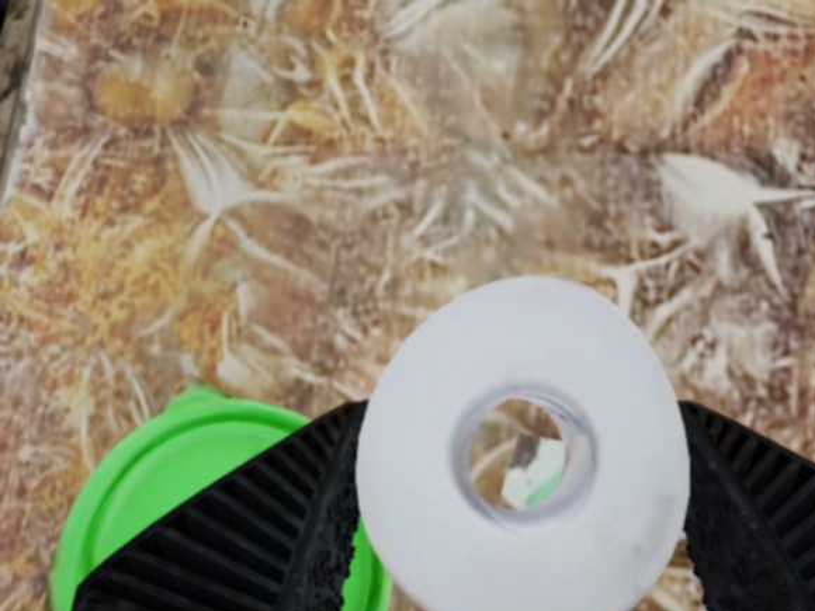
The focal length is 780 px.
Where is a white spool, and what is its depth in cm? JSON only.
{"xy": [420, 429], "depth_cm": 11.3}
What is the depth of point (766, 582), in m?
0.098
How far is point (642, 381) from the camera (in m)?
0.115
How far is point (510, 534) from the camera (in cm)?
11.1
